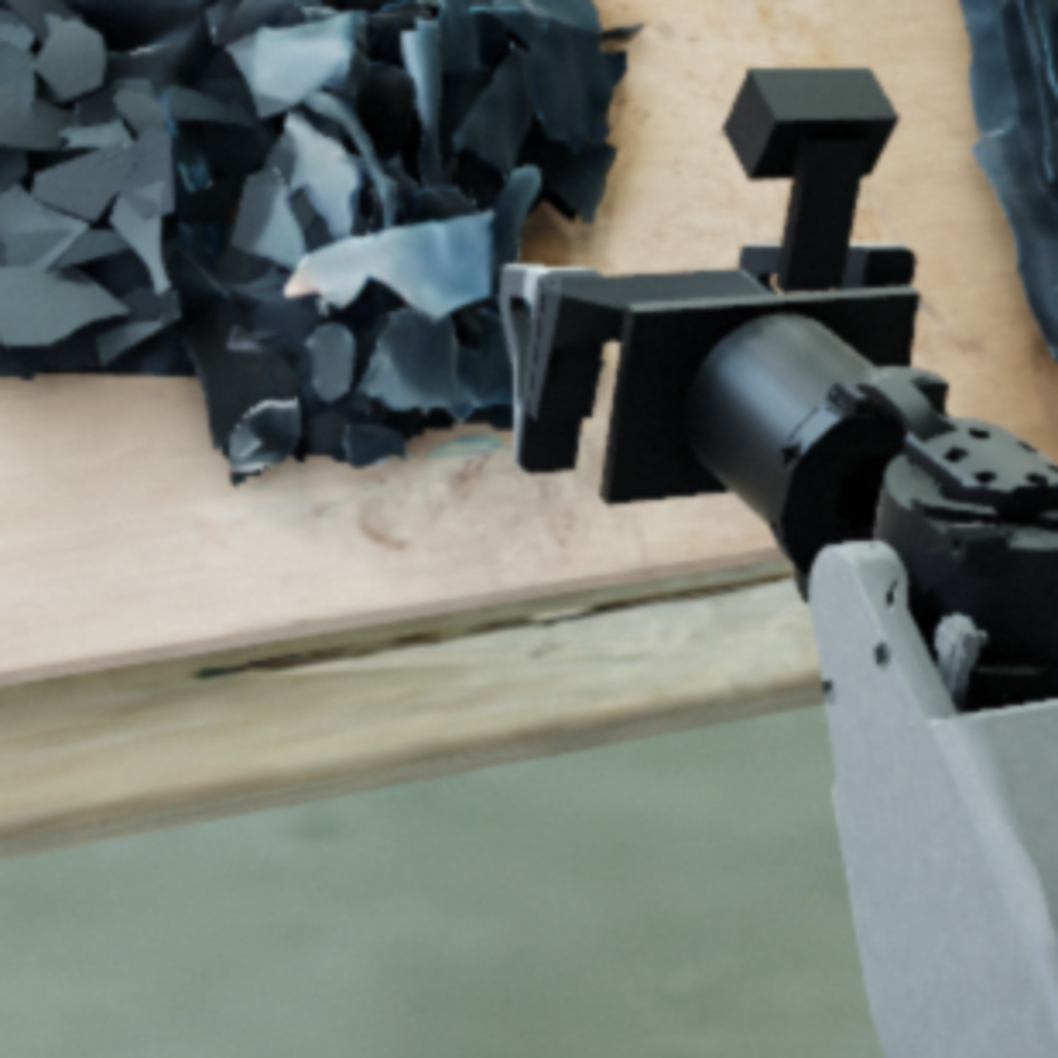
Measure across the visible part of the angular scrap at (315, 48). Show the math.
Physical span: about 4.8 cm
Endpoints: (247, 81), (355, 30)
Span in pixels = sqrt((355 - 247)^2 + (81 - 30)^2) = 119 px
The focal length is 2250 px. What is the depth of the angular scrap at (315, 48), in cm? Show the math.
Distance from the camera = focal length * physical span / span in pixels = 2250 * 4.8 / 119 = 90.8 cm
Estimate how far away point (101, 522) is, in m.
0.860
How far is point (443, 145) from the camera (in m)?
0.922
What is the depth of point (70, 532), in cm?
85.5
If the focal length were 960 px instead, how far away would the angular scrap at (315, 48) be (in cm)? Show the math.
Distance from the camera = focal length * physical span / span in pixels = 960 * 4.8 / 119 = 38.7 cm
